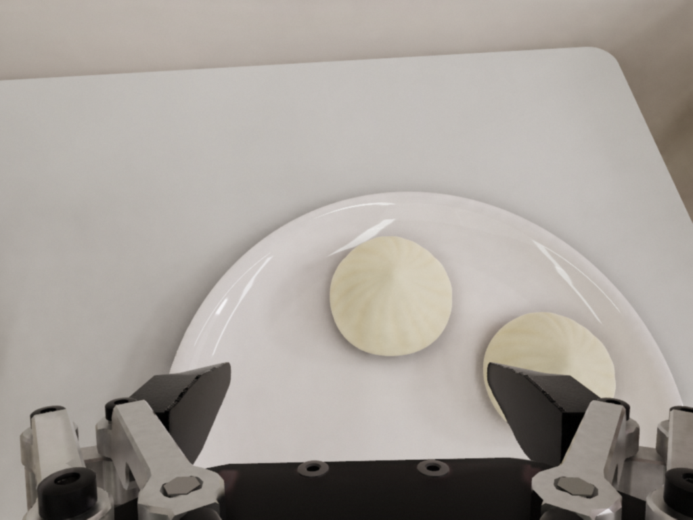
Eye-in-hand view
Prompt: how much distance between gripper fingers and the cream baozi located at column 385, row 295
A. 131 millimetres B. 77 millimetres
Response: A

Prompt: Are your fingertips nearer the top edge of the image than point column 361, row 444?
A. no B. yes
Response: B

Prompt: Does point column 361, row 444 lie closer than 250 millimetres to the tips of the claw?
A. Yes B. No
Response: A

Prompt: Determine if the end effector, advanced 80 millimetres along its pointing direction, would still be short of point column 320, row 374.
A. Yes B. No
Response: A

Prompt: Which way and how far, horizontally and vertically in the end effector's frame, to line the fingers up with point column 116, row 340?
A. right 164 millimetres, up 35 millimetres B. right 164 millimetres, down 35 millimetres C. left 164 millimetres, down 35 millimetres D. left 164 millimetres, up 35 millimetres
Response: C

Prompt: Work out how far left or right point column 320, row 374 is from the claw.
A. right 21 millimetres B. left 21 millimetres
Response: B

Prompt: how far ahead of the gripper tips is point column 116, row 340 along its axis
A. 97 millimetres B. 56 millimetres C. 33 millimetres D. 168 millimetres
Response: D

